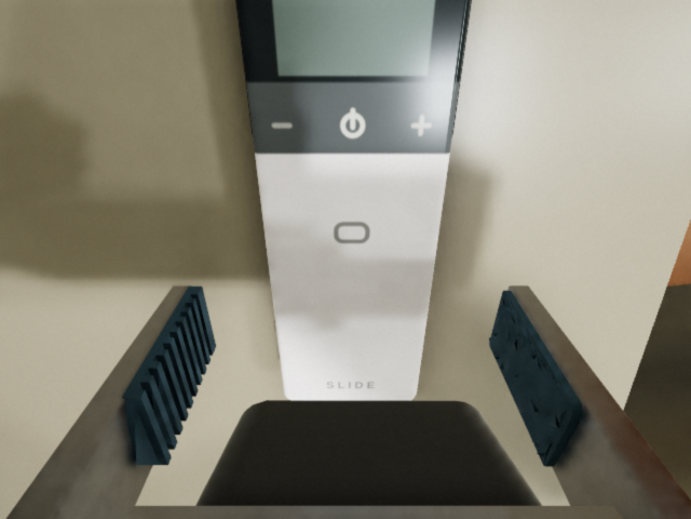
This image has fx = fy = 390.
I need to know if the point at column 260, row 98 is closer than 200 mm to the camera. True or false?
True
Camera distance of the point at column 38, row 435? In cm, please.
Depth: 20.7 cm.
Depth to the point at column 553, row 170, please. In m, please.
Depth: 0.131 m.
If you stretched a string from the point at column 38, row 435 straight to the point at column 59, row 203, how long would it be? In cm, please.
Looks like 14.7 cm.
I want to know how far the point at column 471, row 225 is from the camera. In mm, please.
Around 142 mm.
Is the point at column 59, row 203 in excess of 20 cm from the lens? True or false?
False
